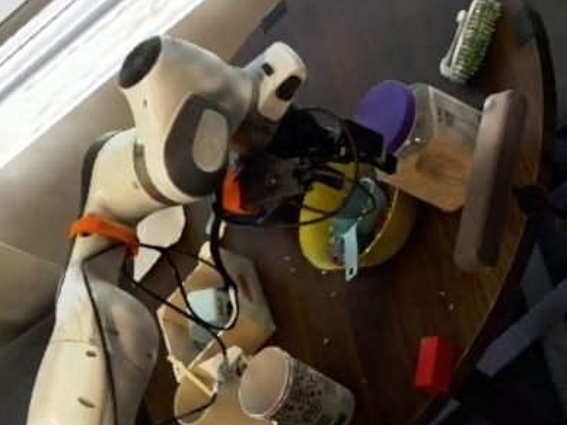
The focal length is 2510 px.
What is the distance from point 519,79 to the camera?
9.883 ft

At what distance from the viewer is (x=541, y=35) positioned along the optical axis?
9.939ft

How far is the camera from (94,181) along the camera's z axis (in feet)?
9.018

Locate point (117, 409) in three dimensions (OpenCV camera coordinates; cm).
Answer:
(-16.8, 19.9, 254.3)

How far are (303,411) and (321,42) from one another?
595mm

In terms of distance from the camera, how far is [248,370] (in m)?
3.027

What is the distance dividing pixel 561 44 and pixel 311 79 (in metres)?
0.919

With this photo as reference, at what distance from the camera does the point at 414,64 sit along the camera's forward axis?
3184 mm

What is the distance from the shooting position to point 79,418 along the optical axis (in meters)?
2.522

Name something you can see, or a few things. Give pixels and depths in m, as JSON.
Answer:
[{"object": "yellow bowl", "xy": [389, 245], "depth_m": 3.041}, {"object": "red block", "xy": [430, 357], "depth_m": 2.915}, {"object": "patterned paper cup", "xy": [318, 408], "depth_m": 2.999}]

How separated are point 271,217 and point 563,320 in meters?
0.471

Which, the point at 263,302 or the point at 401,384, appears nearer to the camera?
the point at 401,384

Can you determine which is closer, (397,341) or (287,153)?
(287,153)

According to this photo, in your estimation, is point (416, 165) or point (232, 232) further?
point (232, 232)

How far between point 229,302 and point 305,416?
0.314 meters

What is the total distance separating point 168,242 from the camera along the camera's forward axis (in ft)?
11.331

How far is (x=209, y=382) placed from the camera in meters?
3.166

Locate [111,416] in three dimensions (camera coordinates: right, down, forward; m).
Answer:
(-0.173, 0.206, 2.537)
